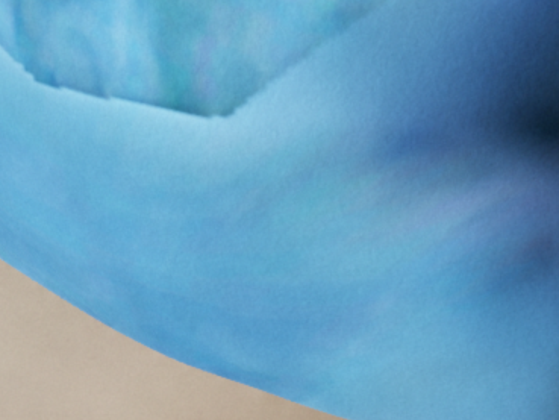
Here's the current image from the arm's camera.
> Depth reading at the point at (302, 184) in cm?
The camera depth at the point at (302, 184) is 23.0 cm.
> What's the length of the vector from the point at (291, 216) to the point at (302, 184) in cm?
The Euclidean distance from the point at (291, 216) to the point at (302, 184) measures 1.0 cm.
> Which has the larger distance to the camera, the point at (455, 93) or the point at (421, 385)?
Of the point at (455, 93) and the point at (421, 385), the more remote from the camera is the point at (421, 385).
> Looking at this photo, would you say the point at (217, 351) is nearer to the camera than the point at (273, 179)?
No.
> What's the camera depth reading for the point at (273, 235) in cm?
In camera coordinates, the point at (273, 235) has a depth of 24.2 cm.
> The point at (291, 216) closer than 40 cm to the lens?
Yes.
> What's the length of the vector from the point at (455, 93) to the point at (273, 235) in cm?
From the point at (455, 93) to the point at (273, 235) it is 5.3 cm.
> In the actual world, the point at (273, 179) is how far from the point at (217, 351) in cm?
The point at (273, 179) and the point at (217, 351) sit about 6.9 cm from each other.
